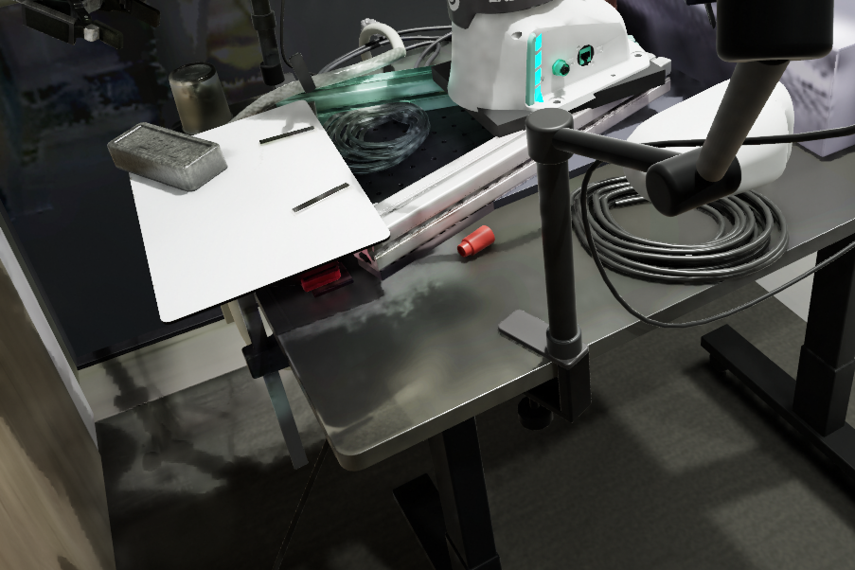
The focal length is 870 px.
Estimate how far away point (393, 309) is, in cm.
76.3
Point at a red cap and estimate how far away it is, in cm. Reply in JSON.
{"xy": [484, 234], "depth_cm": 81.1}
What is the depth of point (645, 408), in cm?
180.8
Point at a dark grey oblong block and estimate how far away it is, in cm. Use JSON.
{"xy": [168, 167], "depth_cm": 85.0}
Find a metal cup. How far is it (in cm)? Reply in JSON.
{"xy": [193, 85], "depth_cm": 103.2}
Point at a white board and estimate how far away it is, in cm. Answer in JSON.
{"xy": [258, 213], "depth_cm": 80.9}
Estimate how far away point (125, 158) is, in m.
0.891
